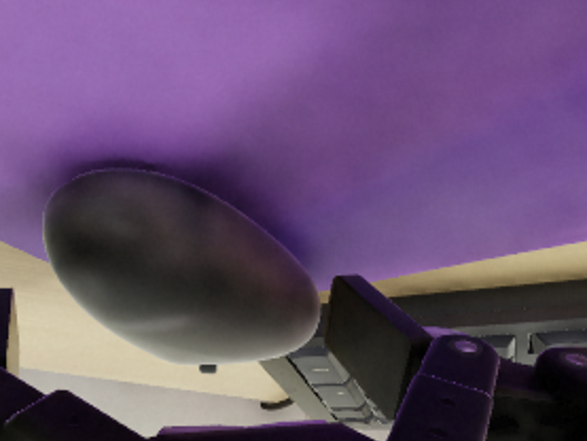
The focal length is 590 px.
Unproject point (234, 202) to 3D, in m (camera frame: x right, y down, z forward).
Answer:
(-0.017, -0.004, 0.155)

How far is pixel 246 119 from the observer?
0.407 feet

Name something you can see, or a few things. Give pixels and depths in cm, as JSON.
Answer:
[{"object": "black computer mouse", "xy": [119, 259], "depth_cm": 12.5}]

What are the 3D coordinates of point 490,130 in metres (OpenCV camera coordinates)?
(0.034, -0.017, 0.140)

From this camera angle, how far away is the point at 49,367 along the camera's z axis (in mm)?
344

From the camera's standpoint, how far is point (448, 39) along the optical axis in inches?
4.46

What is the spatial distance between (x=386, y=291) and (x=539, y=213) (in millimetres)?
70

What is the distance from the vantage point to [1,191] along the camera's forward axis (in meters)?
0.136

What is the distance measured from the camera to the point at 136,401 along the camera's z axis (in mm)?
386

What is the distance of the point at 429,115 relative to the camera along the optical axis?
0.132m

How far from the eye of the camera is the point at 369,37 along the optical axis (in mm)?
109

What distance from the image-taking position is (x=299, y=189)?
0.501ft
